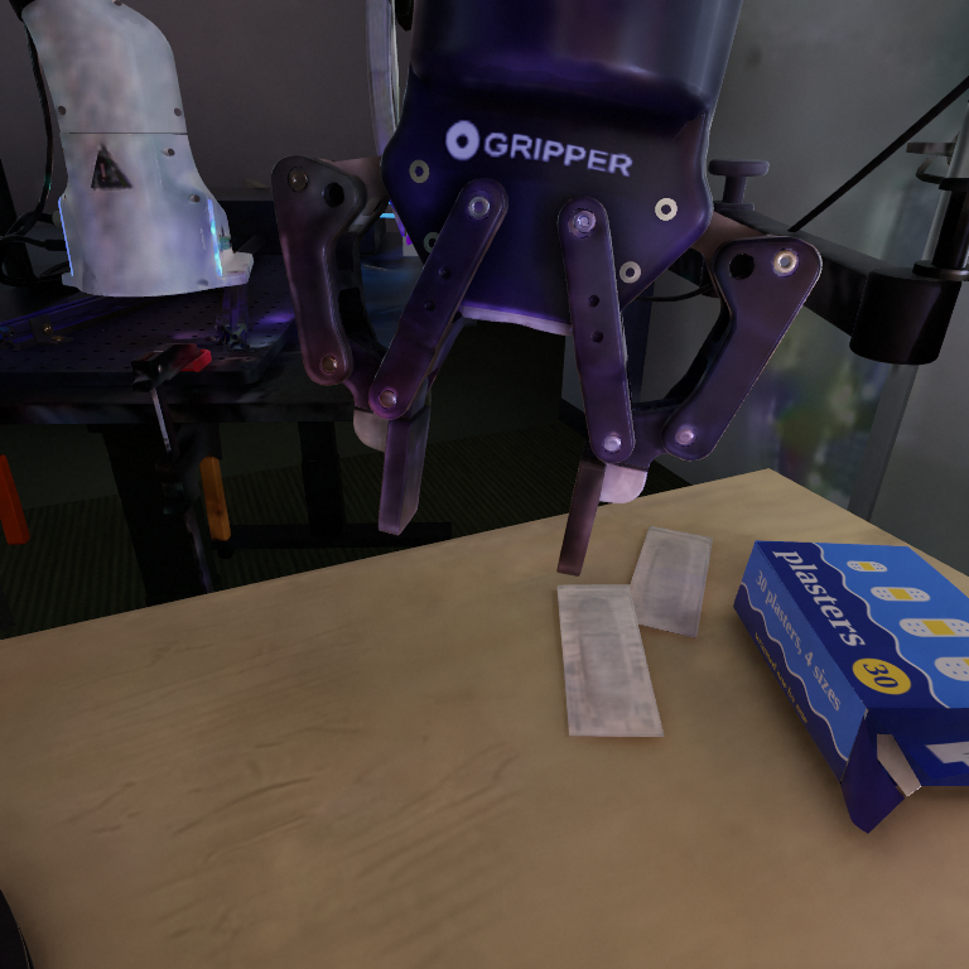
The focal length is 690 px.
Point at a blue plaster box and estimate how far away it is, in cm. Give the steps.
Position in the image: (839, 622)
Edges: (817, 542), (952, 785)
Apparent size = √((952 − 817)² + (785 − 542)²) = 278 px
Physical size ≈ 10.5 cm
Distance from the camera = focal length × physical size ÷ apparent size = 690 × 10.5 ÷ 278 = 26.1 cm
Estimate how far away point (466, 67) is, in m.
0.144
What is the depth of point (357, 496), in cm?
202.8
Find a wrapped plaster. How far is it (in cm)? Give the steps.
Position in the image: (656, 579)
Edges: (633, 574), (704, 587)
Apparent size = √((704 − 633)² + (587 − 574)²) = 72 px
Physical size ≈ 3.5 cm
Distance from the camera = focal length × physical size ÷ apparent size = 690 × 3.5 ÷ 72 = 33.5 cm
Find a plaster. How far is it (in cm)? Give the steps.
Position in the image: (592, 688)
Edges: (564, 664), (645, 658)
Apparent size = √((645 − 564)² + (664 − 658)²) = 81 px
Physical size ≈ 3.6 cm
Distance from the camera = focal length × physical size ÷ apparent size = 690 × 3.6 ÷ 81 = 30.7 cm
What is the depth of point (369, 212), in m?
0.191
